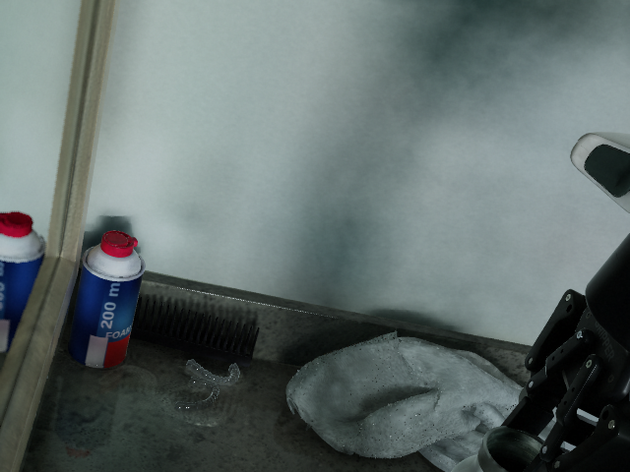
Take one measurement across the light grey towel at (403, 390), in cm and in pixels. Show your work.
Actual span ≈ 13.1 cm
Edge pixels: (382, 458), (420, 339)
Apparent span = √((420 − 382)² + (458 − 339)²) = 125 px
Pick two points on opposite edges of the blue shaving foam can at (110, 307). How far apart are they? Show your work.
Actual span ≈ 6.1 cm
Edge pixels: (76, 302), (134, 312)
Apparent span = √((134 − 76)² + (312 − 302)²) = 59 px
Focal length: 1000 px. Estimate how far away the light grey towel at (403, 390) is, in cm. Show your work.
Distance from the camera = focal length × actual span ÷ apparent span = 1000 × 13.1 ÷ 125 = 104.8 cm
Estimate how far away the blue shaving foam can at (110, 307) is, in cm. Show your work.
Distance from the camera = focal length × actual span ÷ apparent span = 1000 × 6.1 ÷ 59 = 103.4 cm
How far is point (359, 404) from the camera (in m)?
1.072
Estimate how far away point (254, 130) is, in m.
1.031
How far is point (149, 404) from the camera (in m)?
1.038
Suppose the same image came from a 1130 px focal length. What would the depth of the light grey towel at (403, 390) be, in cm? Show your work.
Distance from the camera = focal length × actual span ÷ apparent span = 1130 × 13.1 ÷ 125 = 118.4 cm
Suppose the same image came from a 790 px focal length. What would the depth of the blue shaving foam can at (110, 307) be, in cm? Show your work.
Distance from the camera = focal length × actual span ÷ apparent span = 790 × 6.1 ÷ 59 = 81.7 cm
